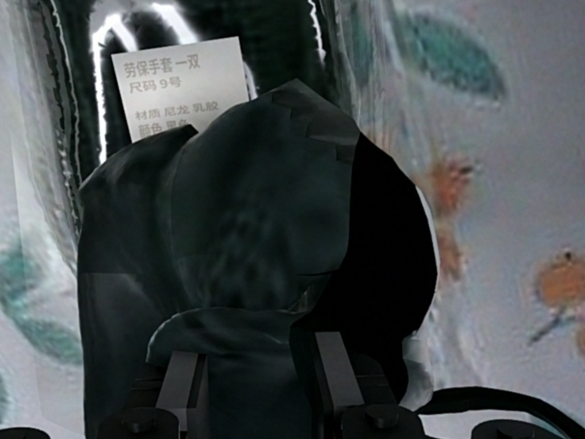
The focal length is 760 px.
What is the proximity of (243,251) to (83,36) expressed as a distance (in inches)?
4.67

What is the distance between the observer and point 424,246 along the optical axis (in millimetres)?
176

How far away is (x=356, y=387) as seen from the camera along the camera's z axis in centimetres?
12.7

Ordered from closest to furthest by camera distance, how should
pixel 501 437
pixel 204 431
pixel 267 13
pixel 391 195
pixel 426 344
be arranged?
pixel 501 437 → pixel 204 431 → pixel 426 344 → pixel 391 195 → pixel 267 13

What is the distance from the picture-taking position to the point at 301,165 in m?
0.160

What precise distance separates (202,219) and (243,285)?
2.4cm

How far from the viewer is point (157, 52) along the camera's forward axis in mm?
233

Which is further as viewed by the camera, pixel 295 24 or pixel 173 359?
pixel 295 24

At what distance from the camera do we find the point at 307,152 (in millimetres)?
163

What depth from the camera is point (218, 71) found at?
0.233m

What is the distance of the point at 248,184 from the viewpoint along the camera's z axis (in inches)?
6.37

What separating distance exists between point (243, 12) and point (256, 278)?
112mm

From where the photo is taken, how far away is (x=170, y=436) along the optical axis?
4.27 inches

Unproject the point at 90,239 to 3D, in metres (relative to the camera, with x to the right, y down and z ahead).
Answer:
(-0.054, 0.005, 0.198)

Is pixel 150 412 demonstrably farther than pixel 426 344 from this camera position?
No

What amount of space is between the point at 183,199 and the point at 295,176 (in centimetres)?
3.0

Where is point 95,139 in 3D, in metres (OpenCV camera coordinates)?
(-0.064, -0.026, 0.245)

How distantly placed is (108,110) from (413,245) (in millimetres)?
115

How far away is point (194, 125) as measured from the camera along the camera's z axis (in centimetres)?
23.8

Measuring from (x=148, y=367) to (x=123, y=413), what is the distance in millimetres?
30

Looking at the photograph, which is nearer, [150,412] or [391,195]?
[150,412]

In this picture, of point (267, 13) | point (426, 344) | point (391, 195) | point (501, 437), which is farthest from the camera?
point (267, 13)

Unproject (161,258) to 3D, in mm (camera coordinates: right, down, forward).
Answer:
(-32, 10, 186)
